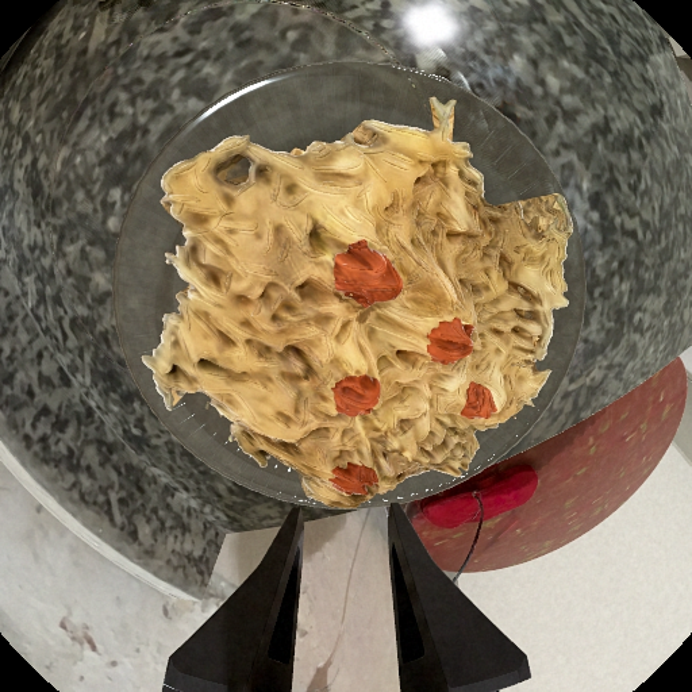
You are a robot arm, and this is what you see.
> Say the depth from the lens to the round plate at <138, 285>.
around 11.0 centimetres
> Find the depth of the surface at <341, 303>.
around 10.0 centimetres
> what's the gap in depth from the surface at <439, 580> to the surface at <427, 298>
around 3.8 centimetres
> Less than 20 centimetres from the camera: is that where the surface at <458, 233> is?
yes
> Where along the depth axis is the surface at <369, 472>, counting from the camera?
around 12.4 centimetres
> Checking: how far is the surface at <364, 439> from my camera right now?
around 12.8 centimetres
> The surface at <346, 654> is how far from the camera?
around 34.4 centimetres
